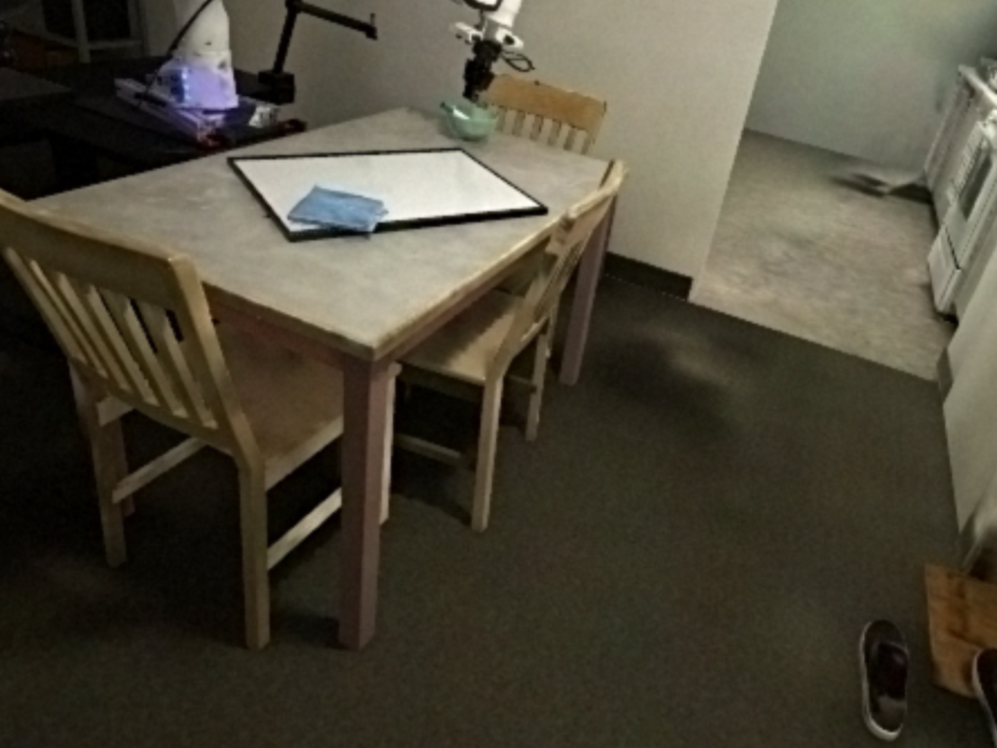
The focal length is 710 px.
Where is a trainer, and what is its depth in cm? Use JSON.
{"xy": [881, 648], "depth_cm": 157.1}
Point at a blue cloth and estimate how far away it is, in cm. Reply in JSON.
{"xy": [360, 219], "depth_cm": 139.1}
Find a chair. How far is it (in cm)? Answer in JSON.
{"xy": [302, 409], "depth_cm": 137.8}
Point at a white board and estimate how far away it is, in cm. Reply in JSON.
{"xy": [459, 185], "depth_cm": 169.4}
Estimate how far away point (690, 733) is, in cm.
141.6
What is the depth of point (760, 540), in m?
1.92
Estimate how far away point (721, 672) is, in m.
1.55
